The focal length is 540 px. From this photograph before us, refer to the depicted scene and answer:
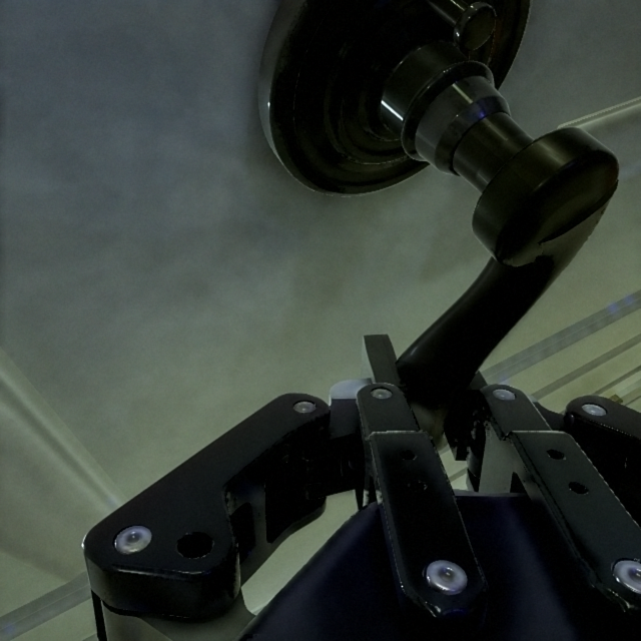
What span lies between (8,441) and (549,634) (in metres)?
0.166

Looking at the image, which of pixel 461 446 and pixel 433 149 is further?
pixel 461 446

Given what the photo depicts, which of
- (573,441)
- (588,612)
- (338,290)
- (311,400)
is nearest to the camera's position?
(588,612)

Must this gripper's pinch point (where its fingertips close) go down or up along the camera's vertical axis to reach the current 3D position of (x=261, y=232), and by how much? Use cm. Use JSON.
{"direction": "up", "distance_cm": 3.7}

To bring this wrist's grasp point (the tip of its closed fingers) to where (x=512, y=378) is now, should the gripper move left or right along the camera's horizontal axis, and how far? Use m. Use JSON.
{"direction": "right", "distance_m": 0.121}

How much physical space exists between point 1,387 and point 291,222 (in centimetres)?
8.9

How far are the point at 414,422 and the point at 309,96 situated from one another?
0.070 meters

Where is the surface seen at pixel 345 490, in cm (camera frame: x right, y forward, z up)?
(0.6, 12.5, -3.9)

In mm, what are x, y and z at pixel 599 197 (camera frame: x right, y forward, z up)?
(48, 93, 21)

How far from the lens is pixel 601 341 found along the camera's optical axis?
0.485m

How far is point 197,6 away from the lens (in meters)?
0.089

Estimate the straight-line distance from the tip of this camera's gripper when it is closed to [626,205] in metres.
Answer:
0.161

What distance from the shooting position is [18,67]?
83 millimetres

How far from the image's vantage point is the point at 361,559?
3.26 inches

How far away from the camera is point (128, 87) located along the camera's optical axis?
0.094 meters

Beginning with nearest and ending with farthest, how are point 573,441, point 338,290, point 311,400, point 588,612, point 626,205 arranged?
point 588,612 < point 573,441 < point 311,400 < point 338,290 < point 626,205

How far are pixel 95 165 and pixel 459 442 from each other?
0.347 feet

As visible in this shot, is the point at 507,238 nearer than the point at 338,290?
Yes

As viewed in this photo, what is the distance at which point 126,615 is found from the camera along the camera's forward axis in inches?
3.15

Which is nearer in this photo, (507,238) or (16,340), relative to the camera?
(507,238)

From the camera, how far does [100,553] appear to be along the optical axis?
79mm

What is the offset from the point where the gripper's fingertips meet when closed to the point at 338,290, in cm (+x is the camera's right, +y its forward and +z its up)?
(-2.2, 1.1, 2.4)

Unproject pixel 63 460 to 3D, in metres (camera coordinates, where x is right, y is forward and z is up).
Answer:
(-0.090, 0.191, -0.049)

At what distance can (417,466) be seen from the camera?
9.4 centimetres

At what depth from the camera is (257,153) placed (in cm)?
12.0

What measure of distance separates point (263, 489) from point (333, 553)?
0.025m

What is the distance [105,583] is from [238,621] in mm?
20
